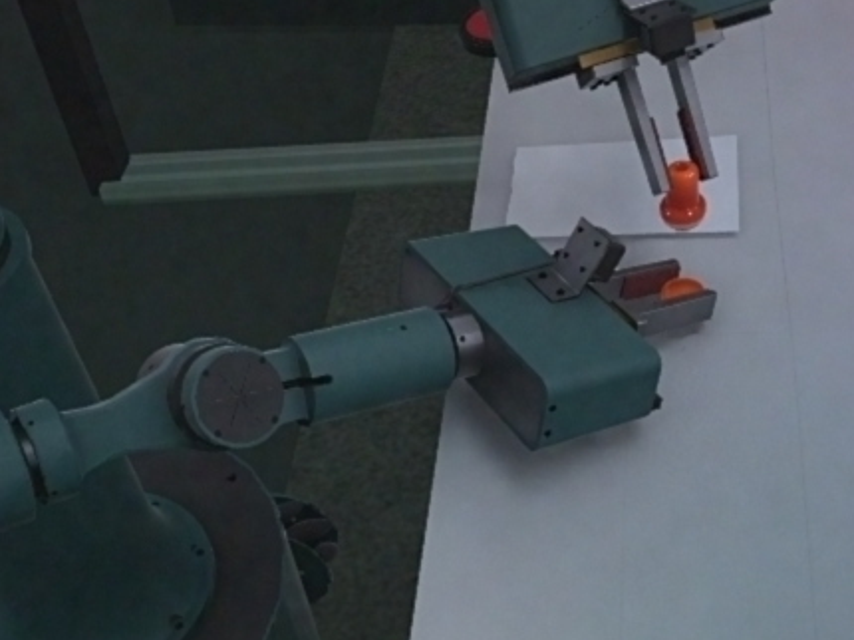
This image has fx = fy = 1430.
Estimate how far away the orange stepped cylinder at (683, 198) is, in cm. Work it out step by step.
Real span ≈ 3.8 cm
Edges: (683, 160), (683, 230)
Span in the image = 230 - 160 = 70 px
Depth = focal length × real span / span in the image = 1430 × 3.8 / 70 = 77.6 cm
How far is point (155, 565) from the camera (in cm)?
130.4
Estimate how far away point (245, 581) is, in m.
1.35
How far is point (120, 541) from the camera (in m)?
1.25
